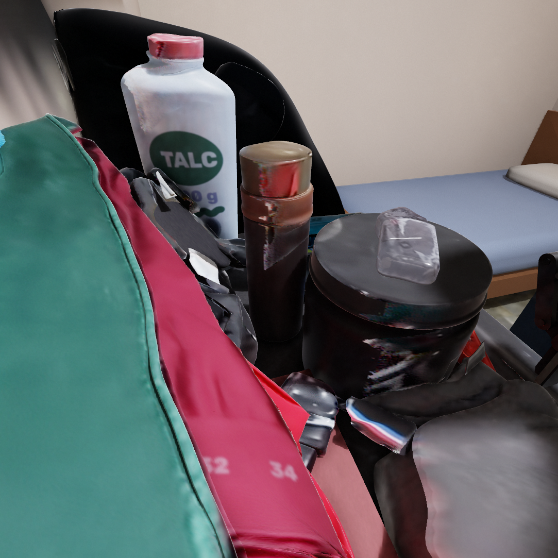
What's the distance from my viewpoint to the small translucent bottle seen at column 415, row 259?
0.169 m

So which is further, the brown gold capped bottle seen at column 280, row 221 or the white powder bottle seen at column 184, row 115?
the white powder bottle

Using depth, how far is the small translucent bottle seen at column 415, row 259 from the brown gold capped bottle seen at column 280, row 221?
0.095 m

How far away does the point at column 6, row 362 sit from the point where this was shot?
0.109 m

